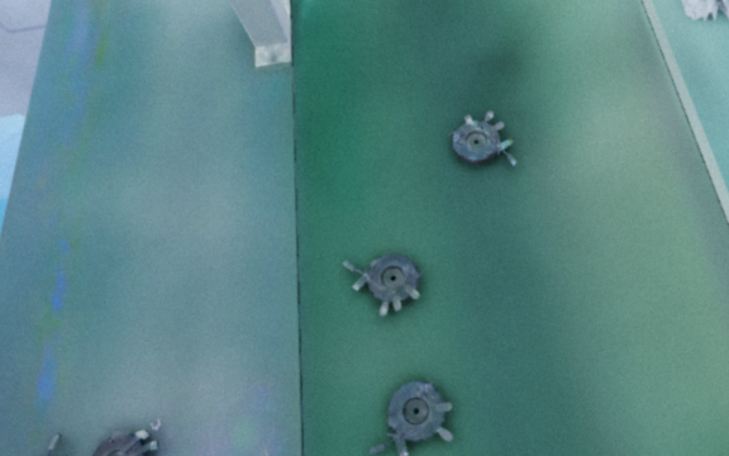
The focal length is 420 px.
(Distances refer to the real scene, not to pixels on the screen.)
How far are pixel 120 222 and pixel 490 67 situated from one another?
37.3 cm

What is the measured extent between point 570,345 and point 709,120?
9.47 inches

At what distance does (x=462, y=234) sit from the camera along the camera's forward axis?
0.348 m

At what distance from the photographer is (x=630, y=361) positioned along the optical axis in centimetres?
26.7

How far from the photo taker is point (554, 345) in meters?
0.287

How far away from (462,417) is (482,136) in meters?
0.243

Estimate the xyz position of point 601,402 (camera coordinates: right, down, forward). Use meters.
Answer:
(0.172, 0.125, 0.261)

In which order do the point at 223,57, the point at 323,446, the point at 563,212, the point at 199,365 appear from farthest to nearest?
the point at 223,57 > the point at 199,365 > the point at 563,212 > the point at 323,446

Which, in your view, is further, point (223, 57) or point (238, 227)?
point (223, 57)

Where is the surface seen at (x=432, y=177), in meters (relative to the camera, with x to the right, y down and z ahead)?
(0.065, -0.042, 0.380)

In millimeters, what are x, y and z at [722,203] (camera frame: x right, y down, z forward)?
(295, -22, 299)

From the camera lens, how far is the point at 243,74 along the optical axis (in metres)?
0.487

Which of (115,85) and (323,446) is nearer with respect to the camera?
(323,446)

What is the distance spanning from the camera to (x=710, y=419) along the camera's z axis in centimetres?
23.5

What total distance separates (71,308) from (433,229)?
0.316m

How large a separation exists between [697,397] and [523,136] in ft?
0.842

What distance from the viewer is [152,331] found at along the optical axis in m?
0.380

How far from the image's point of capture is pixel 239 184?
426mm

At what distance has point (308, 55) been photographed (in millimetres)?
481

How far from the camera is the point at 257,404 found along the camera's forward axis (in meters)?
0.328

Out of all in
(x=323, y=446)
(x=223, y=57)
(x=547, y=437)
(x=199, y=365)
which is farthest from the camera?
(x=223, y=57)

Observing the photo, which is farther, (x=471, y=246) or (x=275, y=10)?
(x=275, y=10)

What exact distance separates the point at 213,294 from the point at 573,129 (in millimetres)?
346
